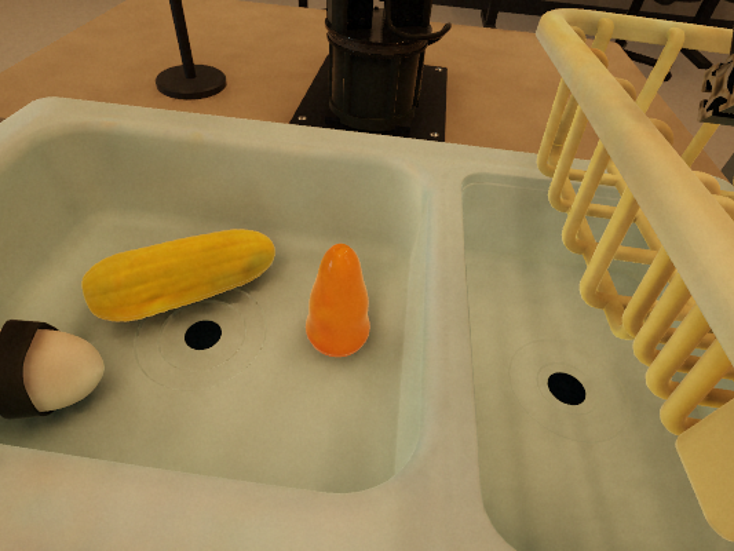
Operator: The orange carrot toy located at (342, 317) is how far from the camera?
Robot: 19.7 cm
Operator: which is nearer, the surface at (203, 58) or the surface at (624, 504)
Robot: The surface at (624, 504)
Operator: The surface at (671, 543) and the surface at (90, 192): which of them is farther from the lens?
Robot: The surface at (90, 192)
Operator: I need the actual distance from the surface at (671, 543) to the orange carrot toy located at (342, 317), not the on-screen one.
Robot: 14.7 cm
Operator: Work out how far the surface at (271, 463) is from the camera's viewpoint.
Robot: 17.8 cm
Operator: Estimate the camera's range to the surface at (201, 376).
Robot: 20.4 cm
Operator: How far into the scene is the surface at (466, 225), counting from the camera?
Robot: 25.1 cm
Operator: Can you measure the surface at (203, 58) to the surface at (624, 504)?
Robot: 61.5 cm
